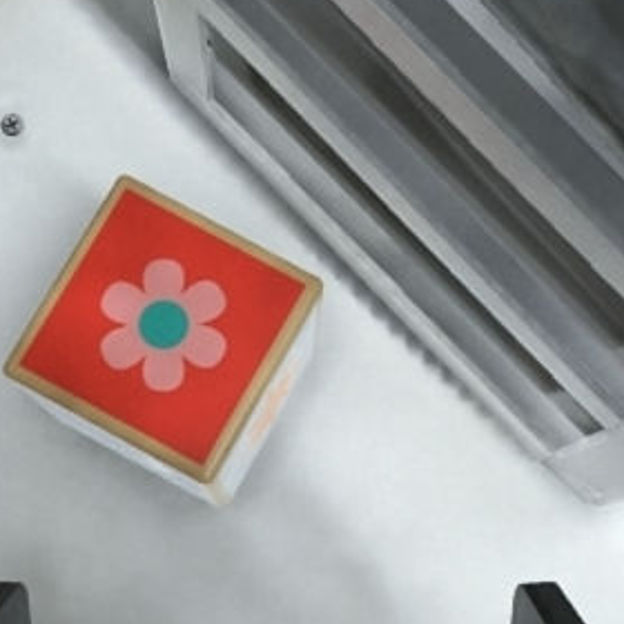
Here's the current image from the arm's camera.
**Question:** Where along the depth axis is the colourful toy cube seen at 199,310, counting from the camera?
**Answer:** 8.8 inches

**Question:** What's the range from the camera to point 157,235?
**Answer:** 9.0 inches

**Question:** In this picture, how far from the camera is point 281,573?
**Answer:** 10.3 inches

